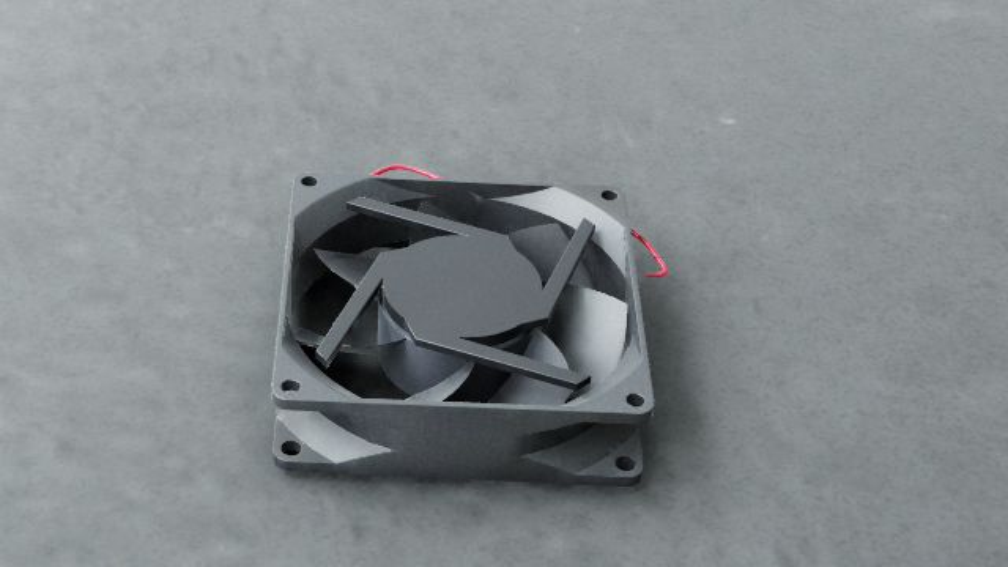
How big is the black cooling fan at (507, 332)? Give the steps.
Real size ≈ 9.7 cm
Edges: (278, 311), (645, 345)
Size in the image = √((645 − 278)² + (345 − 311)²) = 369 px
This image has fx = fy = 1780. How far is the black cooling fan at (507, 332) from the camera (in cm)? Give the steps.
Distance = focal length × real size ÷ size in the image = 1780 × 9.7 ÷ 369 = 46.8 cm
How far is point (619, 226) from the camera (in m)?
0.48
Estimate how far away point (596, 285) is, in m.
0.49
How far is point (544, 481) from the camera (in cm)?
43.8
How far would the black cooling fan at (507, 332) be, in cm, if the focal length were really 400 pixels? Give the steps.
Distance = focal length × real size ÷ size in the image = 400 × 9.7 ÷ 369 = 10.5 cm
